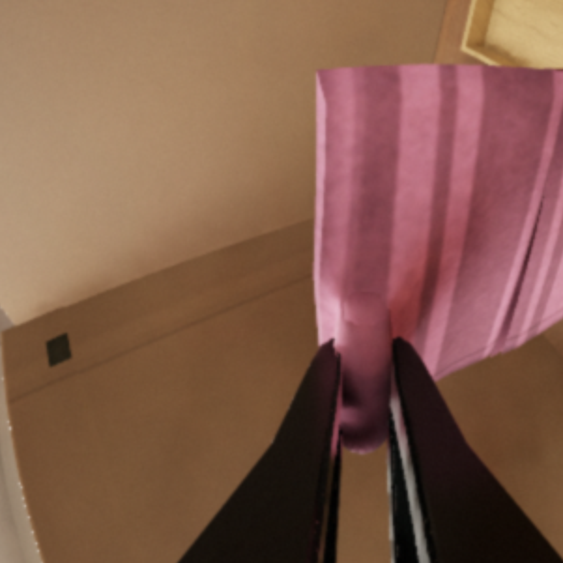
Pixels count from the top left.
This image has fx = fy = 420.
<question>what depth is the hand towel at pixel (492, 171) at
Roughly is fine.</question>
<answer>9 centimeters.</answer>
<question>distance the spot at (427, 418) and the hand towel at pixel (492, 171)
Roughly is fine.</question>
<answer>6 centimeters.</answer>
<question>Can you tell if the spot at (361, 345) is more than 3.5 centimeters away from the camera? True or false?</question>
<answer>True.</answer>
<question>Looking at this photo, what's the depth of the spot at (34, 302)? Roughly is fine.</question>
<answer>62 centimeters.</answer>
